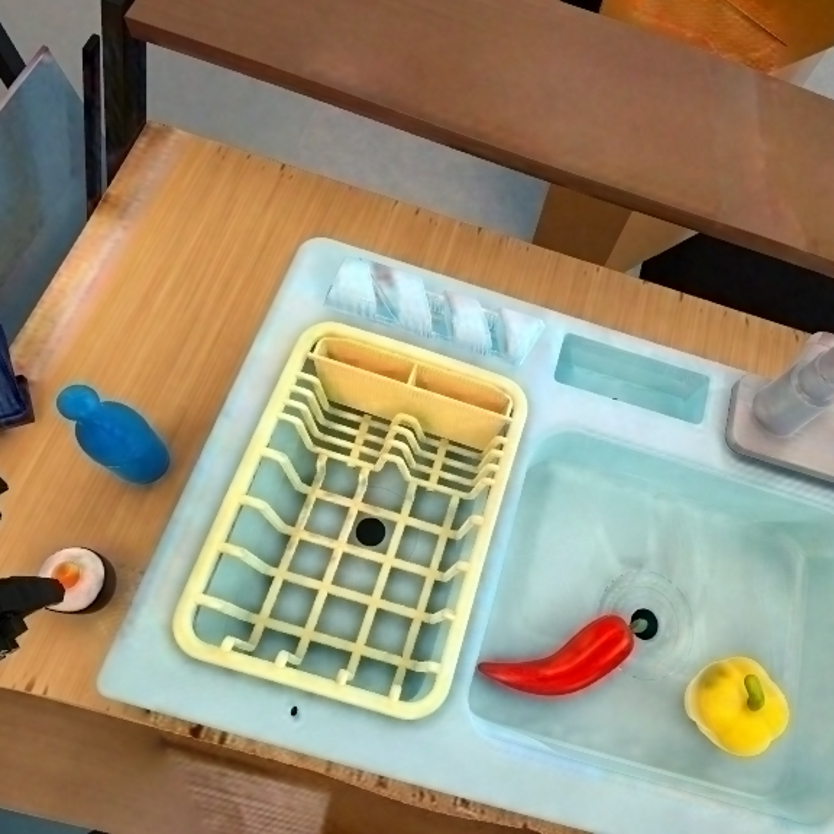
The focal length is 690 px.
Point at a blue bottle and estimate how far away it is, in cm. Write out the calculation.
Position in the image: (145, 451)
Endpoints: (94, 461), (130, 406)
Size in pixels = sqrt((130 - 94)^2 + (461 - 406)^2) = 66 px
True size: about 3.4 cm
Depth = focal length * true size / size in pixels = 690 * 3.4 / 66 = 35.5 cm
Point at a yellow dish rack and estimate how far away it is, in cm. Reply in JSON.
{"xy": [474, 398], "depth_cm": 39.7}
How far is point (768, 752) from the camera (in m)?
0.402
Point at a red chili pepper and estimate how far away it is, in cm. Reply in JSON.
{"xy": [585, 655], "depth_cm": 37.9}
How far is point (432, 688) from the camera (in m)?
0.335
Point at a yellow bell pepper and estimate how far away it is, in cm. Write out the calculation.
Position in the image: (720, 695)
Endpoints: (705, 735), (768, 676)
Size in pixels = sqrt((768 - 705)^2 + (735 - 676)^2) = 86 px
True size: about 4.6 cm
Depth = focal length * true size / size in pixels = 690 * 4.6 / 86 = 36.9 cm
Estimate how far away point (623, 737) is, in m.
0.392
